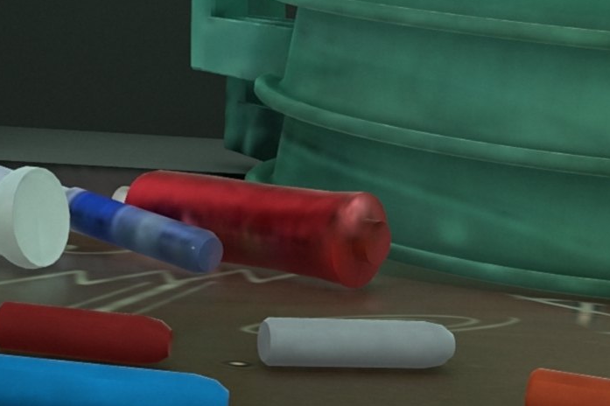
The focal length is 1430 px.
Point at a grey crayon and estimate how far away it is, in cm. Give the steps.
Location: (407, 344)
Opposite edges: (257, 341), (454, 345)
Size in the image = sqrt((454 - 257)^2 + (345 - 341)^2) = 197 px
True size: about 2.8 cm
Distance = focal length * true size / size in the image = 1430 * 2.8 / 197 = 20.3 cm
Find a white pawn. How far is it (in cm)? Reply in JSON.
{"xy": [16, 218], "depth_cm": 26.6}
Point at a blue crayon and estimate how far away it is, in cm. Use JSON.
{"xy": [66, 394], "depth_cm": 15.8}
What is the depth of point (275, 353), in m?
0.196
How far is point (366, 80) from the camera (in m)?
0.305
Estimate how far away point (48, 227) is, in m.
0.274
